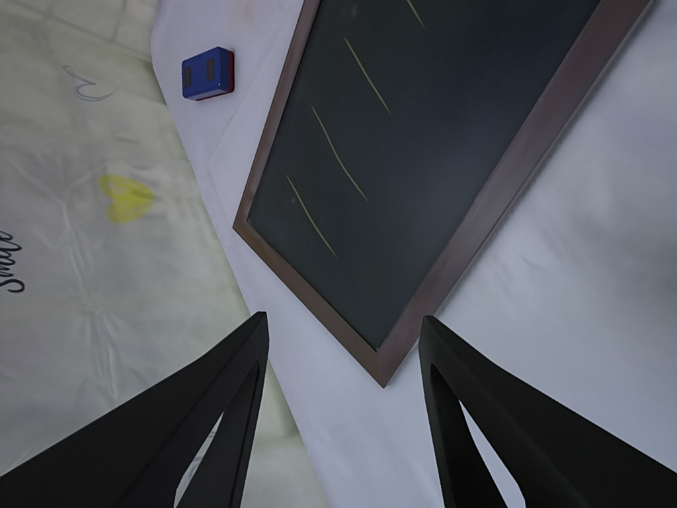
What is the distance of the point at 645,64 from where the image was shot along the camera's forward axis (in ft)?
0.69

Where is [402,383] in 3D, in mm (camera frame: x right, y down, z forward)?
(64, 128, 347)

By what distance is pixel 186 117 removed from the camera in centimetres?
56.6

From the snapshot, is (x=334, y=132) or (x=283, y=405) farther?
(x=283, y=405)

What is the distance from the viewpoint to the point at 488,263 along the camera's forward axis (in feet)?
0.92

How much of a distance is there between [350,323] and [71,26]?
2.098 ft

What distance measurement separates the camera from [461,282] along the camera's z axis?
298mm

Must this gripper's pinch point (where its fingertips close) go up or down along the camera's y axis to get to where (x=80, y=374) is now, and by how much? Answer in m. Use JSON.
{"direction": "down", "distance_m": 0.119}

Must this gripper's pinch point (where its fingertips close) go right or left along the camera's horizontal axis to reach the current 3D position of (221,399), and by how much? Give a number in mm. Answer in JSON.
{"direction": "left", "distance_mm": 26}

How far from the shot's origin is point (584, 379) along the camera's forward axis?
247mm

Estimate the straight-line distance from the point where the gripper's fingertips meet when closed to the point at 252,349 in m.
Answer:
0.03

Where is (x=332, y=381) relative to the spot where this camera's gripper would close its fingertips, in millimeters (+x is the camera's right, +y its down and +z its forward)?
(-9, 126, 298)

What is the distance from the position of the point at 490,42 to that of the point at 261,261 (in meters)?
0.35

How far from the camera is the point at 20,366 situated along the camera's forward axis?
0.39m

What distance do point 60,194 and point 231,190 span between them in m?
0.23

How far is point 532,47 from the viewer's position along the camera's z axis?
0.24 metres

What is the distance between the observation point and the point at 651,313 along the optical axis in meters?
0.22

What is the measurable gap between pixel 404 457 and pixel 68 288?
0.45 meters

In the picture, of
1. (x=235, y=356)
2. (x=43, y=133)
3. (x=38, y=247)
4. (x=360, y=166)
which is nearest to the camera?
(x=235, y=356)

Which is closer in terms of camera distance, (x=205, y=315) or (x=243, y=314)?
(x=205, y=315)

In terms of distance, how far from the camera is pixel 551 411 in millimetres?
60

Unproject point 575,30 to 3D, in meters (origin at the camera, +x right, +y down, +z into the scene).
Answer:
(0.151, -0.142, 0.224)

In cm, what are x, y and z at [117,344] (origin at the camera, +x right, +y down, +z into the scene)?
(-28.0, 11.4, 44.5)

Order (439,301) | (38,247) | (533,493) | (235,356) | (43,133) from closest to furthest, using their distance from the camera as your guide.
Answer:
(533,493), (235,356), (439,301), (38,247), (43,133)

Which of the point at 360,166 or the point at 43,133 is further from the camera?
the point at 43,133

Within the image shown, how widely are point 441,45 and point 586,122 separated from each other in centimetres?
12.4

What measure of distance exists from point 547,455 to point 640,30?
273 mm
